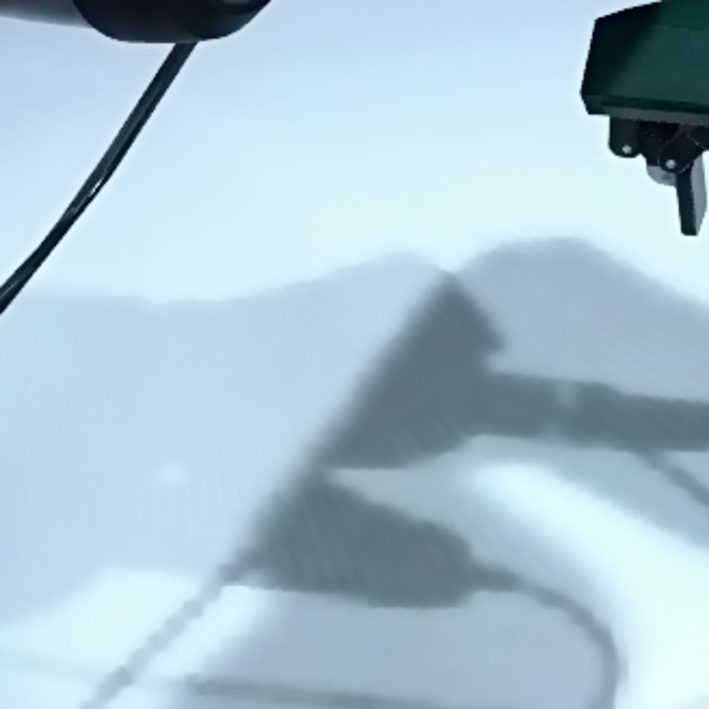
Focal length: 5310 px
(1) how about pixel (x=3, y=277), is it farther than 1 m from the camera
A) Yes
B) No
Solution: A
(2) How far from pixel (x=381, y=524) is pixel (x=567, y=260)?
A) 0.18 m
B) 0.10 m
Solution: A
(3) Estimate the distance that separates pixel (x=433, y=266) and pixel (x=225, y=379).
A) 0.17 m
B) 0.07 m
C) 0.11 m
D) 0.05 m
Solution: C
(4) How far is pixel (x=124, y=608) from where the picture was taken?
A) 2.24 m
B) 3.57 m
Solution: A
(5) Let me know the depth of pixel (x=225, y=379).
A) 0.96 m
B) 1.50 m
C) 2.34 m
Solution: C
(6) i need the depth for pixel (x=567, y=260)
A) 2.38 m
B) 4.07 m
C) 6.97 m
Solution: A
